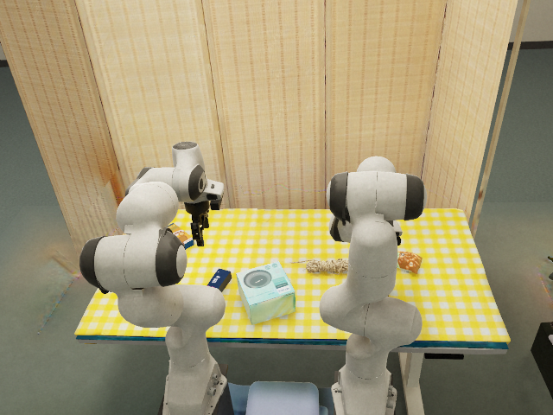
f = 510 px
Please compare the speckled rope located at x=344, y=265 and the surface at x=372, y=266 and say which is nearer to the camera.
Answer: surface at x=372, y=266
Tell me how far it is between the speckled rope located at x=344, y=265 and the teal box located at x=272, y=287. [metres] No need to be exact. Number only.
Answer: 0.3
Range to the snack bag located at x=407, y=258? [metres] No need to be exact. Number only.
Answer: 1.9
